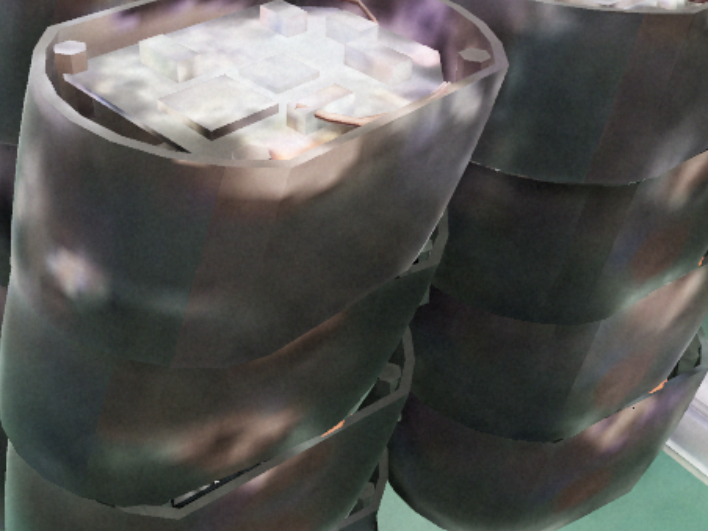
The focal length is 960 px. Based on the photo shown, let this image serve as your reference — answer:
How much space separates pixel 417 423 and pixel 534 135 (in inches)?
3.52

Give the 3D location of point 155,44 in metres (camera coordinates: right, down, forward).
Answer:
(-0.035, -0.039, 0.167)

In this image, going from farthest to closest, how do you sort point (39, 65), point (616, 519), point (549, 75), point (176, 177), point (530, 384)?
point (616, 519) → point (530, 384) → point (549, 75) → point (39, 65) → point (176, 177)

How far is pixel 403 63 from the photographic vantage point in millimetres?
165

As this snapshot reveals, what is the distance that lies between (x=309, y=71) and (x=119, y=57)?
0.04 metres

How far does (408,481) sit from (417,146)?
123 mm

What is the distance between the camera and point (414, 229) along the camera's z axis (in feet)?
0.54

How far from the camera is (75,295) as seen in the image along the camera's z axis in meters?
0.15

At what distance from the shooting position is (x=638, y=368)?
230 mm

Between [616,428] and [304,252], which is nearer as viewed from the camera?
[304,252]

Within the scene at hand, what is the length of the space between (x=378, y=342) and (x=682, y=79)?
78 mm

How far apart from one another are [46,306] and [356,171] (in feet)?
0.18

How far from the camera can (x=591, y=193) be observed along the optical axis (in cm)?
19.6

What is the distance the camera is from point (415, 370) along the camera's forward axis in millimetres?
238

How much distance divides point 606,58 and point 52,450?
0.12m

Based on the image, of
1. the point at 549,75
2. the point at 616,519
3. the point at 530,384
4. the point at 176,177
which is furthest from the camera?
the point at 616,519

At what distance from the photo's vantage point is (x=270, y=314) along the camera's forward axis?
0.15m

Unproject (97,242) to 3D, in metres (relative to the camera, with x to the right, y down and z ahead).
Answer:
(-0.038, -0.004, 0.144)

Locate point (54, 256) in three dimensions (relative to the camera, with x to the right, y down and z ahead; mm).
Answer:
(-47, -2, 150)

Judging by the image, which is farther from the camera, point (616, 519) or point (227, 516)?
point (616, 519)

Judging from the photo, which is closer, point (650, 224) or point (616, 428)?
point (650, 224)

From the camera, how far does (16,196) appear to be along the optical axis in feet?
0.53

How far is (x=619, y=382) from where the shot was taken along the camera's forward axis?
228 millimetres
